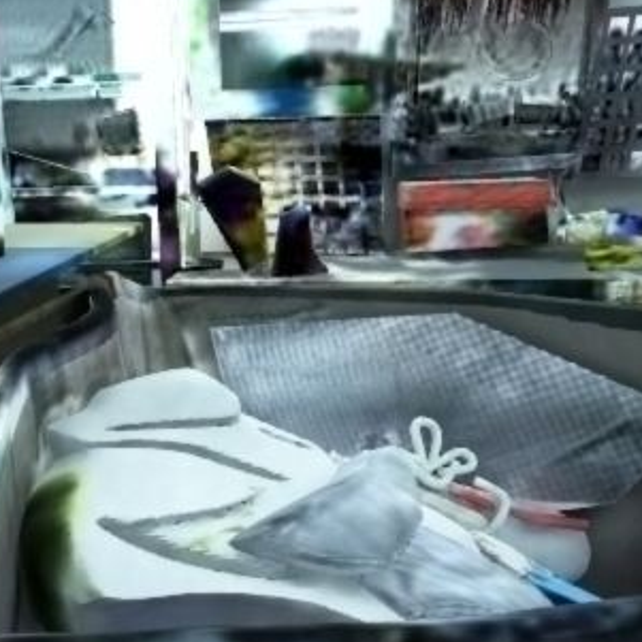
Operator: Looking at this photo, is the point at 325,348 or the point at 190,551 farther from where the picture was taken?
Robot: The point at 325,348.
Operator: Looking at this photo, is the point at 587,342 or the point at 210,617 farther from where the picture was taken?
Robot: The point at 587,342.
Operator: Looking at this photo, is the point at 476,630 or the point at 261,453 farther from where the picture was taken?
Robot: The point at 261,453.
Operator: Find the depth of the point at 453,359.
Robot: 46.9 cm.
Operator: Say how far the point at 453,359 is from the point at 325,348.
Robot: 7.2 cm.
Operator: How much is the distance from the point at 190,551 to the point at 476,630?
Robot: 10.1 cm.
